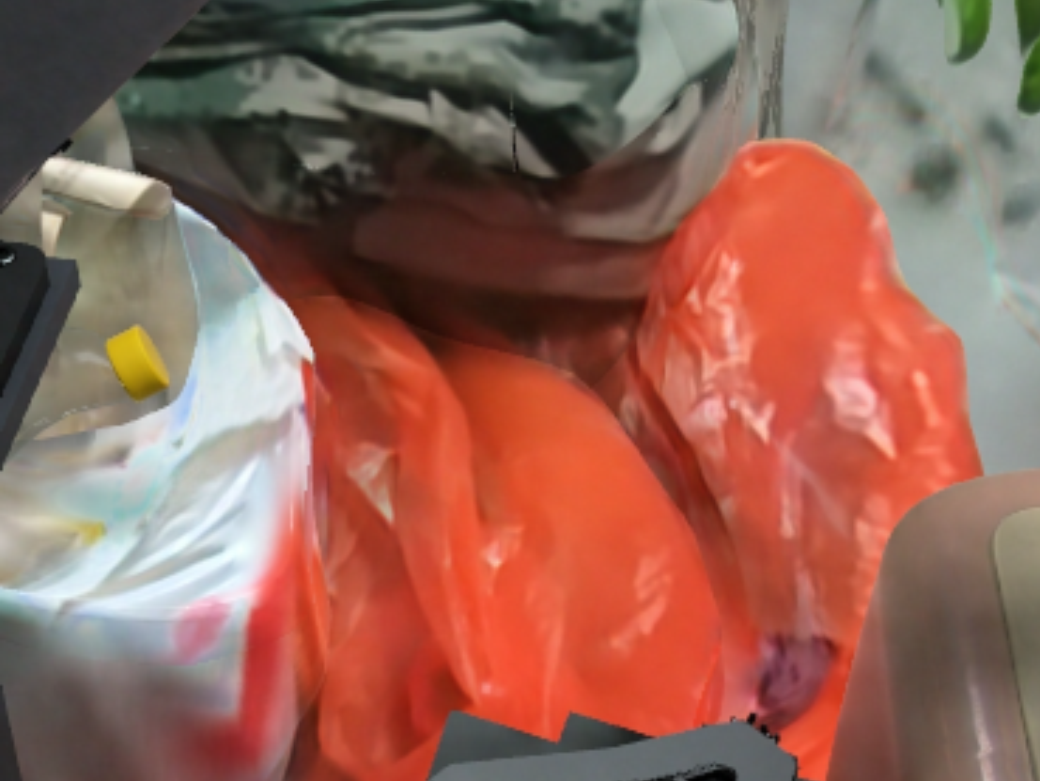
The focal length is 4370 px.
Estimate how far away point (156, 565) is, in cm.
165.0
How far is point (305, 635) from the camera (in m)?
1.666
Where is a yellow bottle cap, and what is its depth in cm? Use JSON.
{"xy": [133, 362], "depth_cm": 161.0}
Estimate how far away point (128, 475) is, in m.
1.695
